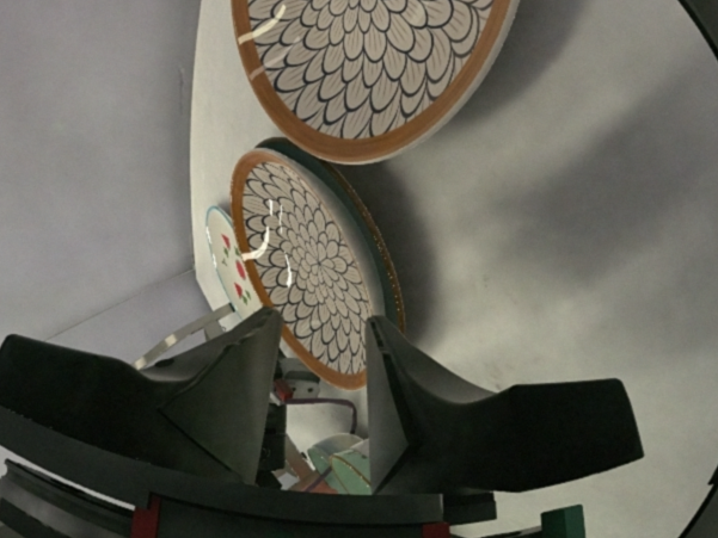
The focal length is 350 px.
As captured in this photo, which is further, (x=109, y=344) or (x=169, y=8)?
(x=109, y=344)

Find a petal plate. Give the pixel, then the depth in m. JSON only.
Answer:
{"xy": [292, 204], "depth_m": 0.281}

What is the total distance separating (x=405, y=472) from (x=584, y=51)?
5.96 inches

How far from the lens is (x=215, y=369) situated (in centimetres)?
7.4

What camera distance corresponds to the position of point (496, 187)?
15.1 cm

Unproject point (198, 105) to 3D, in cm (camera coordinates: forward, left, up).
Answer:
(40.7, 22.0, 22.7)

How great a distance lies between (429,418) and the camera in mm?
65

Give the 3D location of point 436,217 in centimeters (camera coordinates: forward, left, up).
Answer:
(18.8, -4.3, 2.8)

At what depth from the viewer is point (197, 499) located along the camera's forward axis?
0.025 m

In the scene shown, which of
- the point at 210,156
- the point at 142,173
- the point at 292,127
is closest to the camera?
the point at 292,127

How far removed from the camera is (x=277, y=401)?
323 millimetres

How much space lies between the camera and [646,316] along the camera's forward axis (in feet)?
0.367

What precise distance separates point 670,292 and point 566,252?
0.051 meters

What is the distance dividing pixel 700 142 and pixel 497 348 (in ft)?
0.500

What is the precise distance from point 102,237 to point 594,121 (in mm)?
812

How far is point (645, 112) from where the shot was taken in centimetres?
8.5

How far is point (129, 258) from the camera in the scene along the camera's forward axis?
0.737 metres

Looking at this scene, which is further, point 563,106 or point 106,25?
point 106,25
